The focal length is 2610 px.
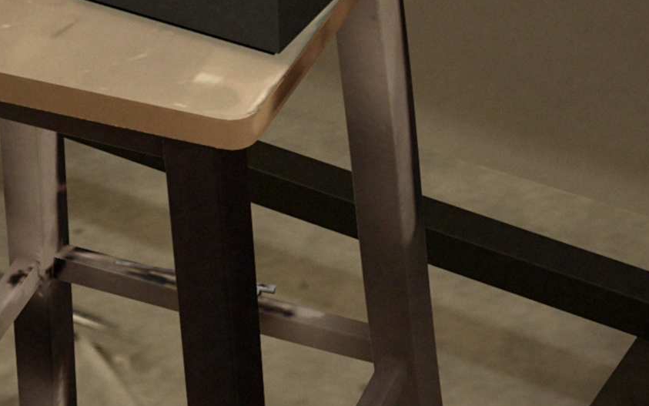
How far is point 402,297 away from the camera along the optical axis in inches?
65.46

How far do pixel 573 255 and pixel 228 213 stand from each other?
0.650 metres

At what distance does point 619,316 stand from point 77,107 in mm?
696

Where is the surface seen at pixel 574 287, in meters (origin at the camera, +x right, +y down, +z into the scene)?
(0.186, 0.063, 1.936)

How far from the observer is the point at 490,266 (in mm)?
1969

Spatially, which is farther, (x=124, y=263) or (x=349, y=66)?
(x=124, y=263)

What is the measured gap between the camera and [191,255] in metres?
1.363

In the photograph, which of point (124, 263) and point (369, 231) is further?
point (124, 263)

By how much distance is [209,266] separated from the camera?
136.0 cm

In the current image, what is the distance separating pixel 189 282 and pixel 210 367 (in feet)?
0.171

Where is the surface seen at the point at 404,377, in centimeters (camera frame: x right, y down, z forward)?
(5.2, 11.4, 170.1)

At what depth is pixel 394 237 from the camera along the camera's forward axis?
1.632m

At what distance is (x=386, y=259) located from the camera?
1648 millimetres

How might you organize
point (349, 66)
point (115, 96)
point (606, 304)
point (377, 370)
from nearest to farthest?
point (115, 96) < point (349, 66) < point (377, 370) < point (606, 304)

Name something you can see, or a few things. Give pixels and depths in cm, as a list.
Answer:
- wooden stool (7,31): 137.3 cm

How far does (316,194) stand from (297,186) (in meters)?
0.017

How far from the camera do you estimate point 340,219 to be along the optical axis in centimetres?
202.5

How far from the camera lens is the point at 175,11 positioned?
53.52 inches
